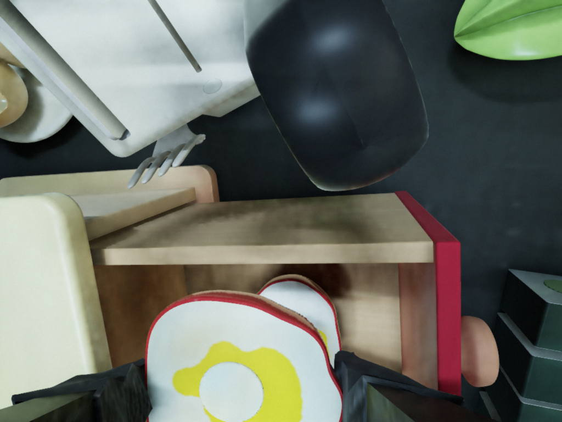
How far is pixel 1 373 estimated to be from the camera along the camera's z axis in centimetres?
10.9

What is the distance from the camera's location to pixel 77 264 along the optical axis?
97 millimetres

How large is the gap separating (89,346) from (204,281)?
3.79 inches

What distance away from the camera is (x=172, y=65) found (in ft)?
0.253

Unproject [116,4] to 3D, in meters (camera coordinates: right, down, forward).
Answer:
(-0.033, -0.042, 0.069)

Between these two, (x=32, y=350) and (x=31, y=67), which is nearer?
(x=31, y=67)

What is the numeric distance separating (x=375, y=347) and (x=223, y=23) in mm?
168

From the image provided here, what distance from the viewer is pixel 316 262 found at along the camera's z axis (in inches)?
3.66

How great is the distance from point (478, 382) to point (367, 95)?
13.4 cm

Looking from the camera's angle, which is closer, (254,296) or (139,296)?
(254,296)

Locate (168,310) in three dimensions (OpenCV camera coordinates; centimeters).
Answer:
(-2.9, 2.6, 8.8)

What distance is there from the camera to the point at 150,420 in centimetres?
9.4

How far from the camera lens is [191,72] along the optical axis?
7.8 cm

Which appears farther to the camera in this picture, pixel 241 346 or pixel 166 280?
pixel 166 280

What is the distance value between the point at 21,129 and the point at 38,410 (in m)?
0.204

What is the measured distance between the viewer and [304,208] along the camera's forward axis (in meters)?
0.146

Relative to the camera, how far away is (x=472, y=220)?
0.173 m

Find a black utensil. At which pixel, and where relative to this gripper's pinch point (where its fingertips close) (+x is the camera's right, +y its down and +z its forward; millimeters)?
[304, 78], offset (12, -58, -77)

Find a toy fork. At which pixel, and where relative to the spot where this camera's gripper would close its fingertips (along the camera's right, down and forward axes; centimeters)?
(182,136), offset (-2.2, -7.3, 1.1)
